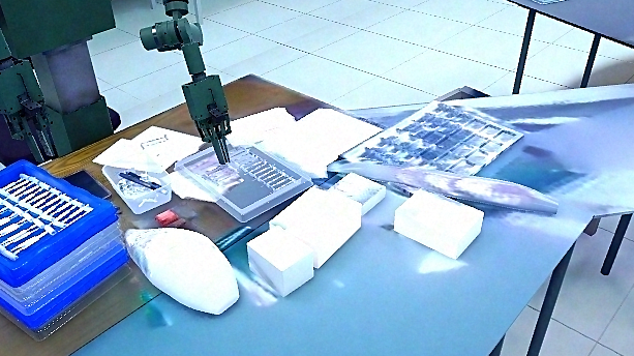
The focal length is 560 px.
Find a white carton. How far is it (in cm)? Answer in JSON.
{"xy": [326, 208], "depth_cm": 123.2}
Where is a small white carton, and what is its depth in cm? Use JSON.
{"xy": [296, 264], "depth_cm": 109.2}
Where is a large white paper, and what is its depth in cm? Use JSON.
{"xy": [321, 139], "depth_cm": 159.5}
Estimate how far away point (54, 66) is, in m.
1.56
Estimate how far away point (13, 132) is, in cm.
127.8
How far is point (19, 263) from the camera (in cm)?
95.4
